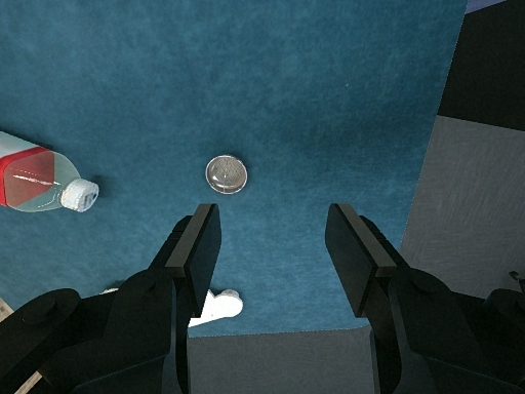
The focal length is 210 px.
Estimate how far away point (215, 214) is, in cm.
8.6
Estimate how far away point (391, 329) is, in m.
0.052
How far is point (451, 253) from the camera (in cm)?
132.5
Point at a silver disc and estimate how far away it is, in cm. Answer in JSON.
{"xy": [231, 173], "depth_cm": 27.6}
